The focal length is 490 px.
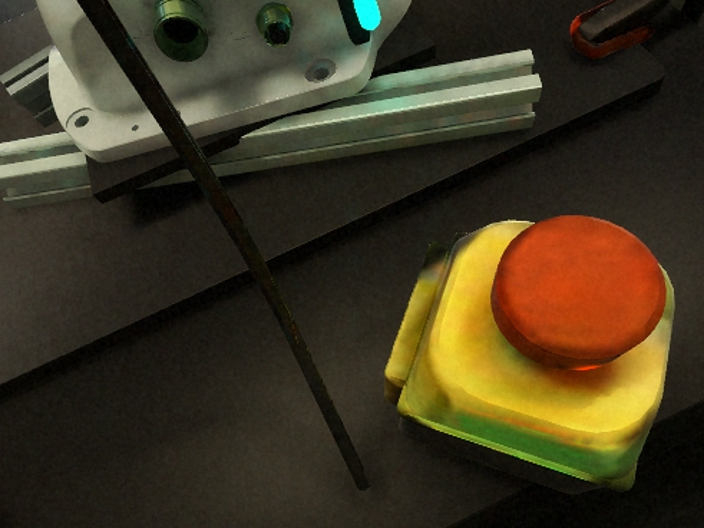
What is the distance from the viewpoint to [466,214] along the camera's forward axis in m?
0.259

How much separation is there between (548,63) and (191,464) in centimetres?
28.4

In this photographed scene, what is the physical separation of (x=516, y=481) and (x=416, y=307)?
87 millimetres

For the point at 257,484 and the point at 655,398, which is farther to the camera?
the point at 257,484

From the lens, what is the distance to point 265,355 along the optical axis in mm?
241

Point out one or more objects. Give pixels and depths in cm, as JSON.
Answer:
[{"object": "emergency stop button", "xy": [585, 332], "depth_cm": 12.5}]

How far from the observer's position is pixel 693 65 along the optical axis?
279 mm

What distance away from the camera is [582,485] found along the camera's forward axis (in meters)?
0.166

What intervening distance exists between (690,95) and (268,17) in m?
0.227

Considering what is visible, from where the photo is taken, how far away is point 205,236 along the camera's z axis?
267 millimetres

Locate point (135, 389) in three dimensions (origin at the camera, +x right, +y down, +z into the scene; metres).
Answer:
(-0.111, 0.064, 0.245)

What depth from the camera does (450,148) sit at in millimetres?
266

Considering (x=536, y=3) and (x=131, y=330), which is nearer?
(x=131, y=330)

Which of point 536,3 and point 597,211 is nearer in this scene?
point 597,211

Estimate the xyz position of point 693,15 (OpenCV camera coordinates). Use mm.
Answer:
(210, -153, 308)

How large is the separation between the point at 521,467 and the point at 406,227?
0.132m

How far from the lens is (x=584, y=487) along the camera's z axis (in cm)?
16.7

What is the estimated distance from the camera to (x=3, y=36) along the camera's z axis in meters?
0.391
